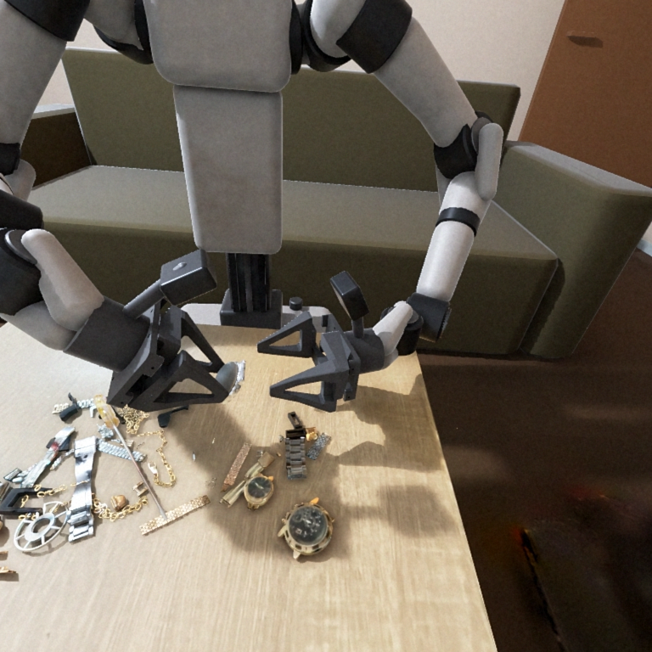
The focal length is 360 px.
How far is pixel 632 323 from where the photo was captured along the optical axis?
5.162 ft

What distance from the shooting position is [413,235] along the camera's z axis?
114.0 centimetres

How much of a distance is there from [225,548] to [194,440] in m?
0.136

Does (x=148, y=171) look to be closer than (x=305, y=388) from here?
No

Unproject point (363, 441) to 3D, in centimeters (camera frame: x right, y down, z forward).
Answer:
(4.8, 14.6, 45.7)

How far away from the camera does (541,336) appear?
1.240 meters

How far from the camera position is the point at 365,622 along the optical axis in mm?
307

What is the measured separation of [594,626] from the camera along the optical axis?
2.210 ft

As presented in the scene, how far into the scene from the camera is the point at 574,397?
1168mm

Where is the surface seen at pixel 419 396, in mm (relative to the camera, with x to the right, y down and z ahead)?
(137, 102, 529)

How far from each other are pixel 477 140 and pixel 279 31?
12.61 inches

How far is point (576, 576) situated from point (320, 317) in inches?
32.84

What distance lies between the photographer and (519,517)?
32.79 inches

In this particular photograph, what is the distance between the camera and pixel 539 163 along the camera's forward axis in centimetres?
128.3

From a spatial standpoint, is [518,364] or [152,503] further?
[518,364]

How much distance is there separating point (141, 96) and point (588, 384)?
6.456ft

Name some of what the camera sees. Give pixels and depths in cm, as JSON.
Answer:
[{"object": "small gold watch", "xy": [255, 497], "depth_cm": 37.7}, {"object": "silver watch band", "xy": [81, 454], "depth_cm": 41.1}, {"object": "wide grey steel watch band", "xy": [298, 449], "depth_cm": 43.6}, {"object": "large watch case", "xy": [313, 521], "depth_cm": 36.0}, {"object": "long yellow handled screwdriver", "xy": [112, 420], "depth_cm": 43.6}]

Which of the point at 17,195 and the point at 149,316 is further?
the point at 17,195
